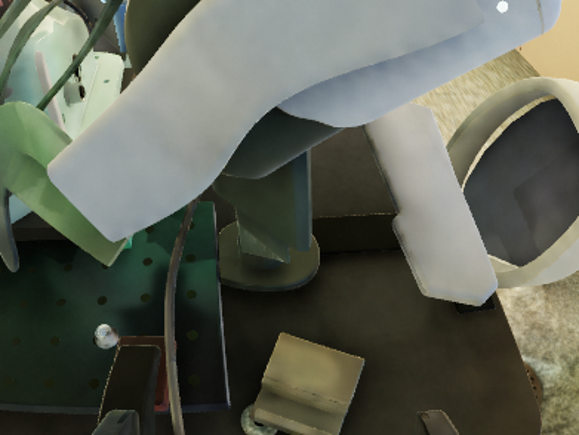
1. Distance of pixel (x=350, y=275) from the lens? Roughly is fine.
26 centimeters
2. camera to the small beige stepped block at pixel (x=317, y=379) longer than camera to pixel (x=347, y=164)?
no
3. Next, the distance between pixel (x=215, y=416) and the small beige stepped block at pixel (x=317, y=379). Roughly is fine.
5 centimeters
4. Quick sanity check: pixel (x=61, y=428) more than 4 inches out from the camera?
yes
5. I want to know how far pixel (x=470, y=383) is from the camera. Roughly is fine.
21 centimeters
